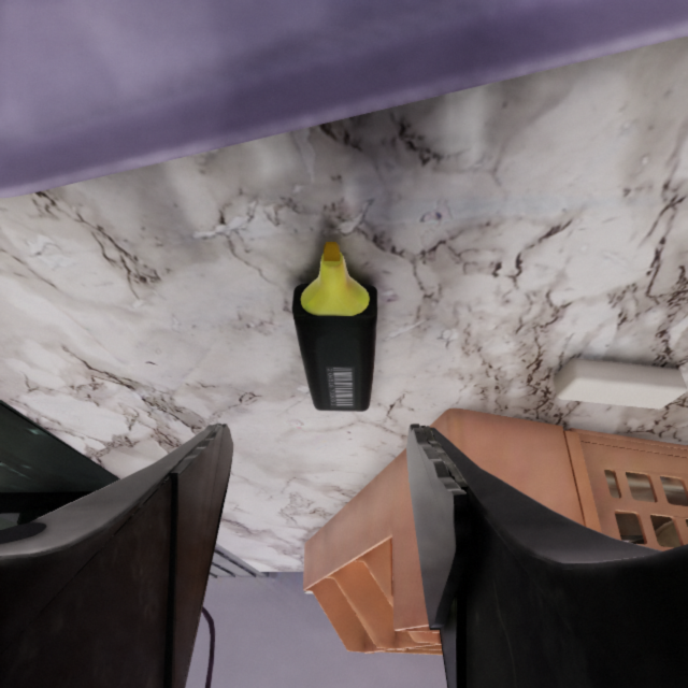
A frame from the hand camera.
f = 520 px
The white eraser located at (650,381) — depth in millimetres? Format: JSON Answer: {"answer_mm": 204}
Who's closer to the camera, the surface at (56,85) or the surface at (116,296)? Format: JSON Answer: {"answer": "surface at (56,85)"}
Please give distance of the white eraser located at (650,381) from the surface at (56,85). (Unit: millimetres) Format: JSON Answer: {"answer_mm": 218}
Say which is nearer to the lens: the surface at (604,387) or the surface at (58,218). Format: JSON Answer: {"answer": "surface at (58,218)"}
